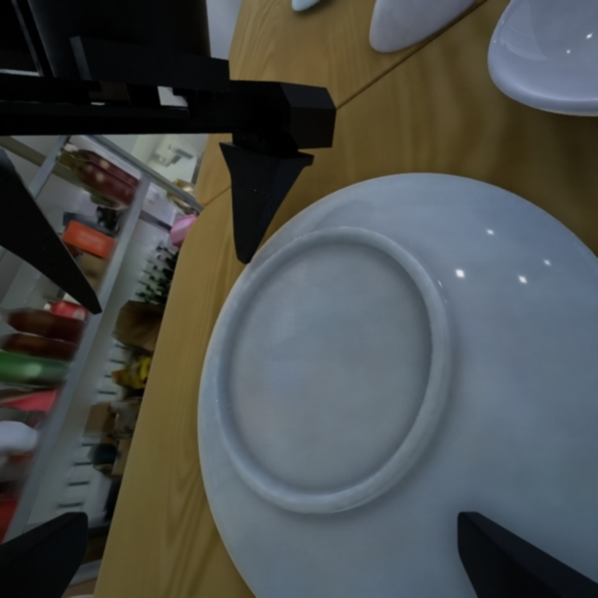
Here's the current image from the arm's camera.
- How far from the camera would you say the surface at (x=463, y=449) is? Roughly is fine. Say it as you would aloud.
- Eight centimetres
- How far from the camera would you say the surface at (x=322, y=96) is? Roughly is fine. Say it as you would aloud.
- Fifteen centimetres
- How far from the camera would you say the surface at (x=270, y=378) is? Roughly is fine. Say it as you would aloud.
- Thirteen centimetres
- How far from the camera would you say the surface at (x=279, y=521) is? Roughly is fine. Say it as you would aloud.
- Eleven centimetres
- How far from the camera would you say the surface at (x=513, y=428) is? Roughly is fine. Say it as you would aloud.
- Eight centimetres
